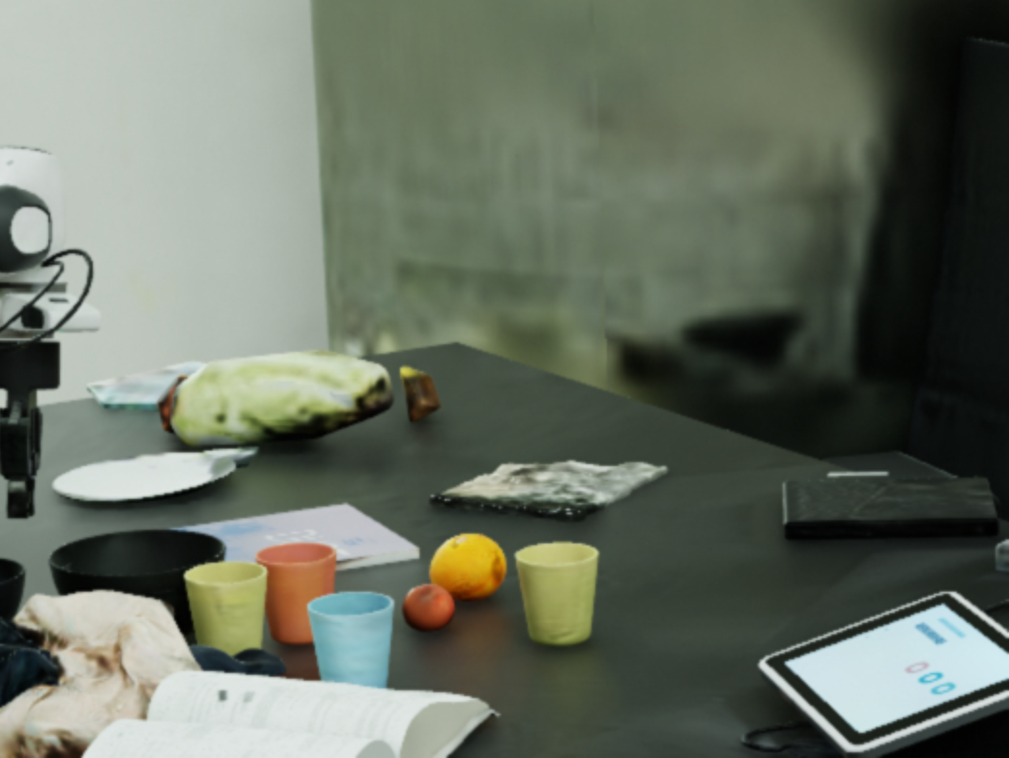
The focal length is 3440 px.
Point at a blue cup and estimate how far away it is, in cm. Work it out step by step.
Pixel: (364, 642)
Edge pixels: (313, 635), (390, 641)
Apparent size = √((390 - 313)² + (641 - 635)²) = 77 px
Real size ≈ 6.9 cm
Distance from the camera = focal length · real size / apparent size = 3440 · 6.9 / 77 = 308.3 cm
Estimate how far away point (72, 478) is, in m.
3.92
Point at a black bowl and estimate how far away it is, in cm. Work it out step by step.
Pixel: (151, 567)
Edge pixels: (50, 565), (224, 557)
Apparent size = √((224 - 50)² + (565 - 557)²) = 174 px
Real size ≈ 16.4 cm
Distance from the camera = focal length · real size / apparent size = 3440 · 16.4 / 174 = 324.2 cm
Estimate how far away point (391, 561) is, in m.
3.53
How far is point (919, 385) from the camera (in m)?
4.96
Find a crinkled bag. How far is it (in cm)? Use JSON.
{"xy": [546, 495], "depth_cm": 372.8}
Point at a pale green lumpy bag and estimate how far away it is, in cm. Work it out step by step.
Pixel: (259, 387)
Edge pixels: (158, 410), (392, 386)
Apparent size = √((392 - 158)² + (410 - 386)²) = 235 px
Real size ≈ 29.1 cm
Distance from the camera = focal length · real size / apparent size = 3440 · 29.1 / 235 = 426.0 cm
